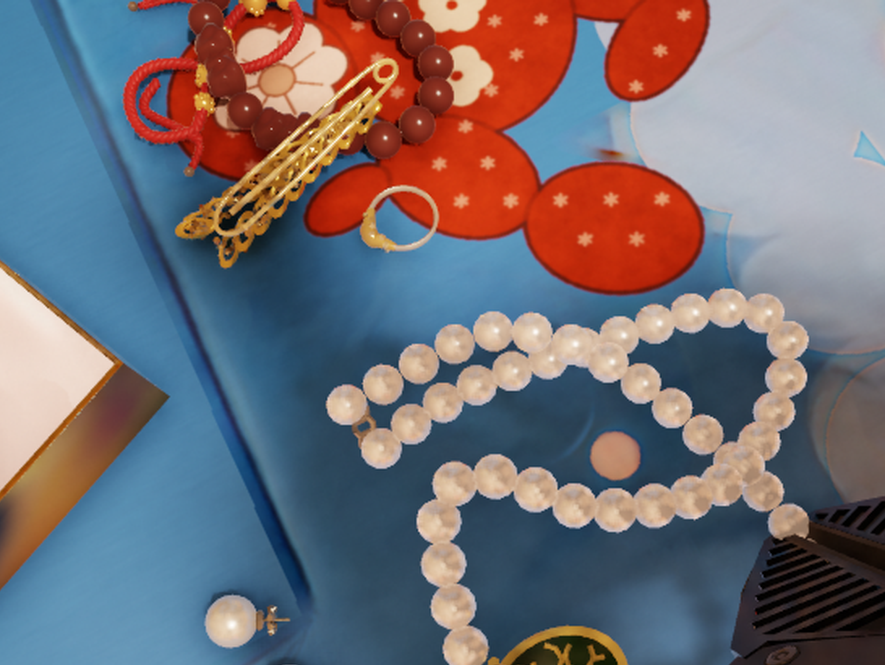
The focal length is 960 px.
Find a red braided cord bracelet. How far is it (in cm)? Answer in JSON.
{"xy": [132, 83], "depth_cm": 30.6}
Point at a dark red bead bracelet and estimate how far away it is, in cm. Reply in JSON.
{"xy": [435, 85], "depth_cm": 29.0}
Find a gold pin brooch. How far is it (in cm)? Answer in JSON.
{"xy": [277, 171], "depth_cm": 28.6}
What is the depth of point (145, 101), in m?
0.309
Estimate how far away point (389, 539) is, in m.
0.261
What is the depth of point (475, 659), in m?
0.157
